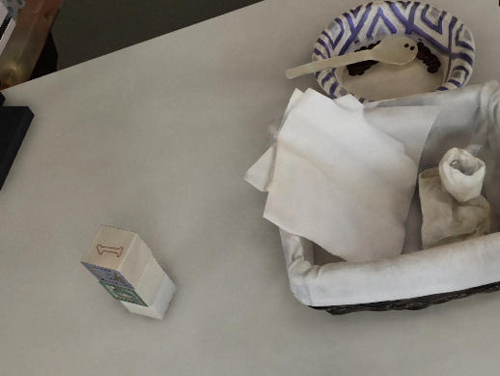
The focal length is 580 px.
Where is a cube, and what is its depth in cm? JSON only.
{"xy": [109, 260], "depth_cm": 39.0}
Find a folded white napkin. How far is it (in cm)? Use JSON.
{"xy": [366, 193], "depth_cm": 45.0}
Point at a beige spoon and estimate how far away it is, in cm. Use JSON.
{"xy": [384, 54], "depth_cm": 57.9}
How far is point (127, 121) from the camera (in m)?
0.584
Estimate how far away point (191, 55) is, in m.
0.625
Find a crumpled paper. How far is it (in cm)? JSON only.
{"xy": [444, 198], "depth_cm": 44.8}
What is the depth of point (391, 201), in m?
0.463
